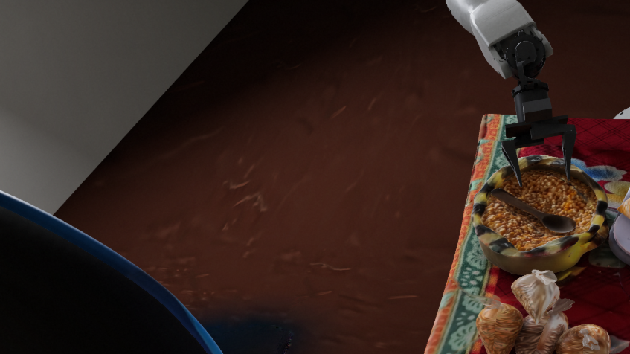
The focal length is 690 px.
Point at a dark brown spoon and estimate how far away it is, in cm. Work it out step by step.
Position in the image: (558, 223)
Edges: (491, 194), (574, 230)
Apparent size = sqrt((574 - 491)^2 + (230 - 194)^2) = 90 px
True size: about 17.6 cm
Distance from the camera = focal length * true size / apparent size = 690 * 17.6 / 90 = 134.9 cm
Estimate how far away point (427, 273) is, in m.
2.296
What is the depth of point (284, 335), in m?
2.228
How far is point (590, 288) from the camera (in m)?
1.191
